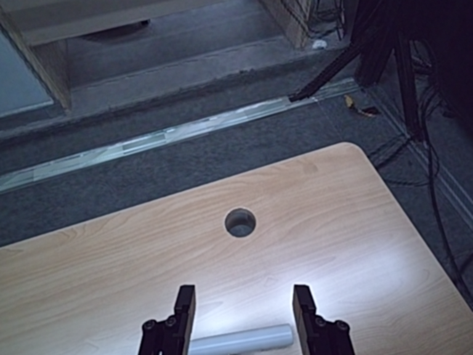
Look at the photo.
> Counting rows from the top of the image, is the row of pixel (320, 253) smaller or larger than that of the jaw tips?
The row number is smaller for pixel (320, 253).
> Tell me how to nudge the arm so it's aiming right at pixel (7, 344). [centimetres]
That's 31 centimetres to the left and 23 centimetres down.
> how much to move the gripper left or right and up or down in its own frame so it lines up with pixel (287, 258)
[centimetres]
In the gripper's frame, pointing the fingers straight at pixel (287, 258) calls for a shift of 7 centimetres to the right and 15 centimetres down.
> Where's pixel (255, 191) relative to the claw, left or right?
Right!
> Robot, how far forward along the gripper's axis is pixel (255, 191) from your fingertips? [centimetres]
33 centimetres more.
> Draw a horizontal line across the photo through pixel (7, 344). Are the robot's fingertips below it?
No.
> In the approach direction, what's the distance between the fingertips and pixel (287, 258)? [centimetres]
24 centimetres or so.
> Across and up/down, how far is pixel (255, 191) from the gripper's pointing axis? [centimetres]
To center pixel (255, 191) on the tool axis, the gripper moves 2 centimetres to the right and 8 centimetres down.
